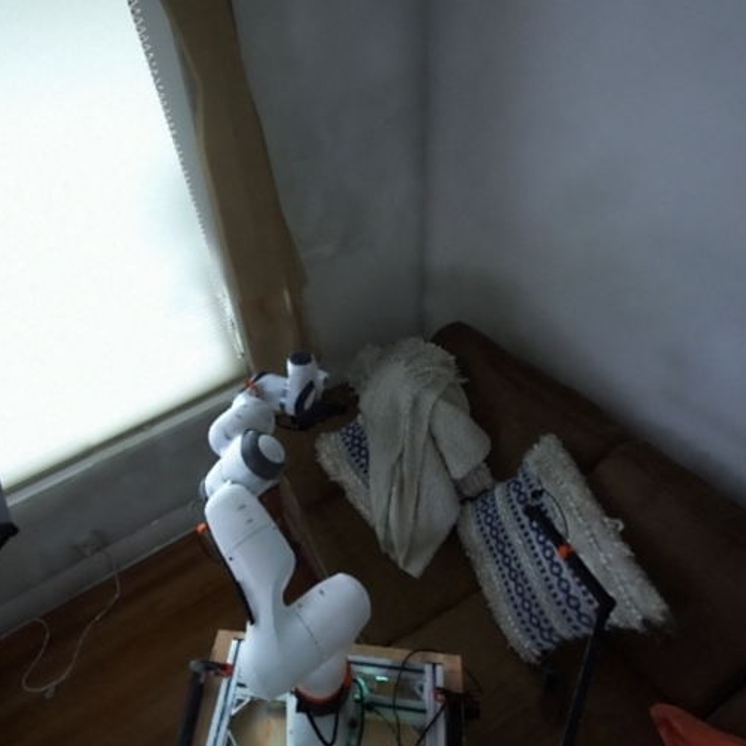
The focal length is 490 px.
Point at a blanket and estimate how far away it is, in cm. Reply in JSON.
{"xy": [403, 418], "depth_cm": 157.6}
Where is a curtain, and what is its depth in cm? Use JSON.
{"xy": [248, 217], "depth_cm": 132.7}
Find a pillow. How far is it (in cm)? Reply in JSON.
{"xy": [352, 471], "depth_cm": 164.5}
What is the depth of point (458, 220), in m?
1.855
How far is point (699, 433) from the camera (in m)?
1.374
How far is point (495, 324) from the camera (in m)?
1.928
